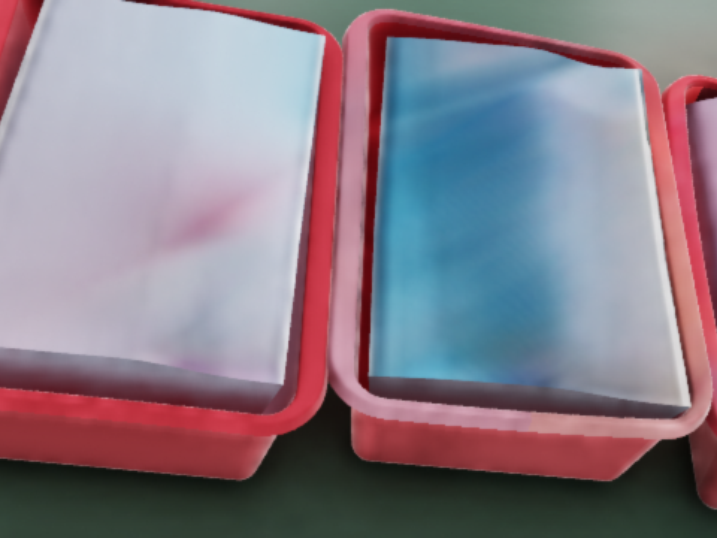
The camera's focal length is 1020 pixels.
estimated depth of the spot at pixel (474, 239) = 41.7 centimeters
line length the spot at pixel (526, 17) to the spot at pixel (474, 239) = 24.6 centimeters
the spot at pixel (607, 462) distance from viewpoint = 42.3 centimeters
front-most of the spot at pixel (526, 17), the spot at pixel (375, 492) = The spot at pixel (375, 492)
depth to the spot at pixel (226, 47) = 44.8 centimeters
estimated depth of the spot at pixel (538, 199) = 43.1 centimeters
